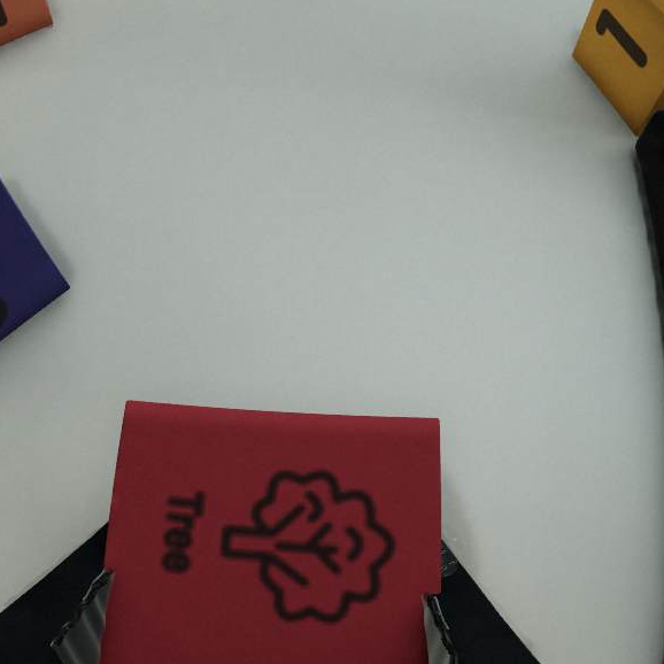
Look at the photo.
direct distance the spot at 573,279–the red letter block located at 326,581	4.9in.
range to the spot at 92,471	5.2in.
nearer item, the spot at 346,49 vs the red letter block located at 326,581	The red letter block located at 326,581.
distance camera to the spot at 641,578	4.9in.
